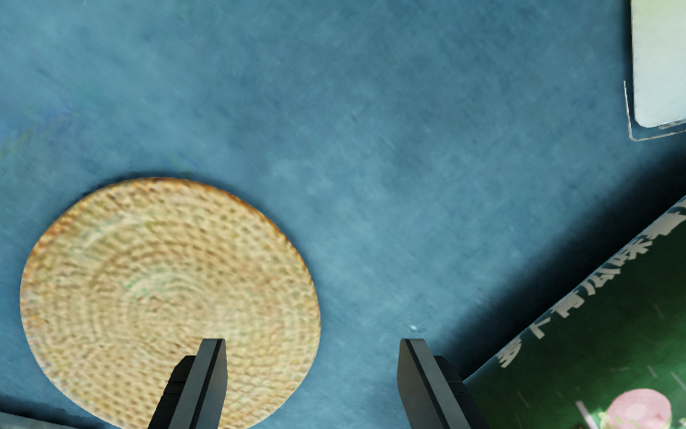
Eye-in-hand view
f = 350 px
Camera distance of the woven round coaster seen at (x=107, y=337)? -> Estimated at 181 millimetres.
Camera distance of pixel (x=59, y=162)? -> Estimated at 154 millimetres.
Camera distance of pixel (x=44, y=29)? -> Estimated at 135 millimetres.
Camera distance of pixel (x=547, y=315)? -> Estimated at 192 millimetres.
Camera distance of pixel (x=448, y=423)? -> Estimated at 96 millimetres.
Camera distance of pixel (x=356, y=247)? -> Estimated at 188 millimetres.
